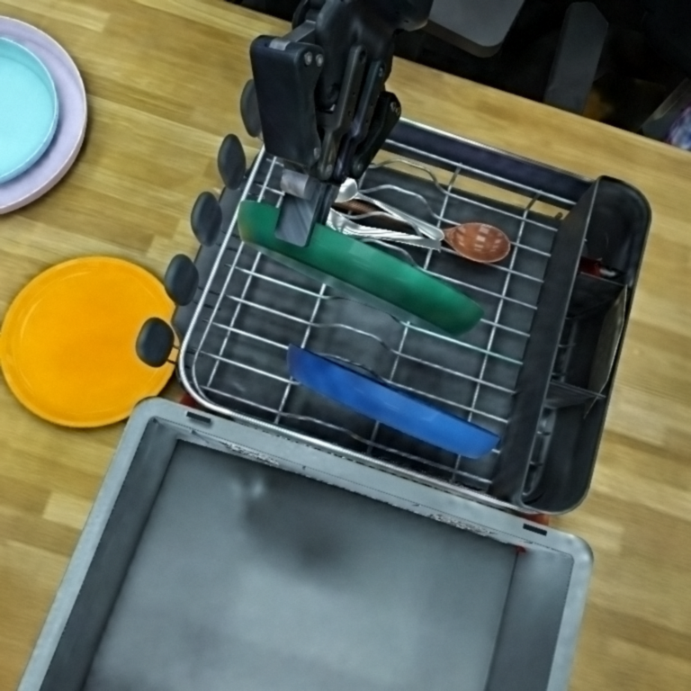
(1) Estimate the real-world distance between the green plate at (377, 266) and the point at (247, 285). (in centimetres) Return JSON.
Solution: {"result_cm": 28.4}
(2) For this image, determine the depth of the brown wooden spoon at (484, 250). (in centimetres) Return JSON.
Solution: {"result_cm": 62.4}
(3) From the camera, how far is the blue plate at (354, 390)? (in centimetres) Return JSON.
Solution: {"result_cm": 41.3}
(4) Depth of the green plate at (377, 266) from the viewer? (in centimetres) Return JSON.
Solution: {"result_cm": 34.0}
(5) Work out how far the cutlery holder at (567, 400) is from the camera's viewpoint. (in centimetres) Return JSON.
Solution: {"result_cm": 54.5}
